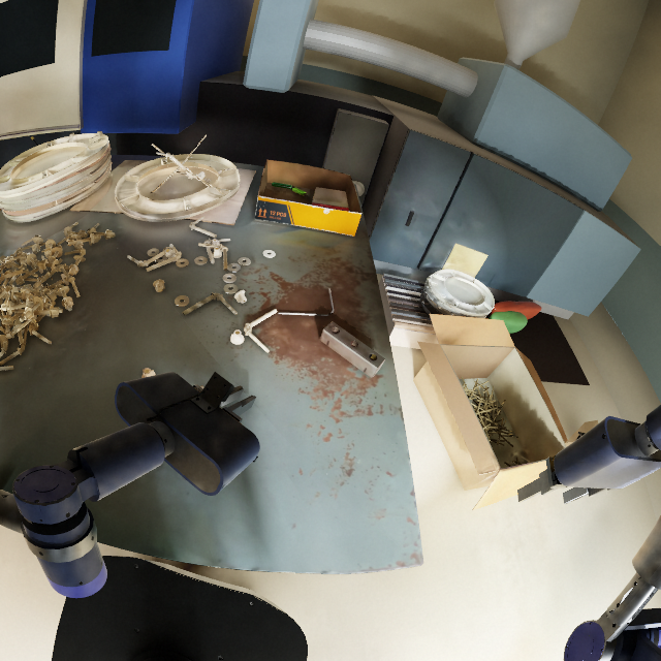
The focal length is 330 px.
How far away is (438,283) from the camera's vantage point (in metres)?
1.84

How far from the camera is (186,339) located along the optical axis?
533mm

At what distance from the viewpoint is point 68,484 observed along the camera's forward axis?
0.17 meters

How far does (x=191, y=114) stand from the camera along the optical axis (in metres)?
1.50

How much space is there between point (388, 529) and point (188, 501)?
10.76 inches

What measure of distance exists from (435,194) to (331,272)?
48.22 inches

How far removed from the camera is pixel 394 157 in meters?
1.59

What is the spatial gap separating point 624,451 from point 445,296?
5.230ft

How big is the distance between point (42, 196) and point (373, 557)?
3.564 ft

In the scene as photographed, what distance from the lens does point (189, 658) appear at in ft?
1.37

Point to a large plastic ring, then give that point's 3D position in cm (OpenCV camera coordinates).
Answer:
(76,157), at (-73.7, -50.3, 67.3)

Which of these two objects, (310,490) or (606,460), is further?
(310,490)

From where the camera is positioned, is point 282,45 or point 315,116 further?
point 315,116

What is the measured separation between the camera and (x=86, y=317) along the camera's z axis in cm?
50.1

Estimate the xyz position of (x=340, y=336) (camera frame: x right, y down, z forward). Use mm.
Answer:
(17, 10, 581)

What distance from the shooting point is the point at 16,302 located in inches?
17.71

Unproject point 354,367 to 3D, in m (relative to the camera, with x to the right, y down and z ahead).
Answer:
(0.043, 0.065, 0.583)

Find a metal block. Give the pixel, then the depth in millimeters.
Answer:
(342, 344), 574 millimeters

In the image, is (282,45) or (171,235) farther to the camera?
(282,45)
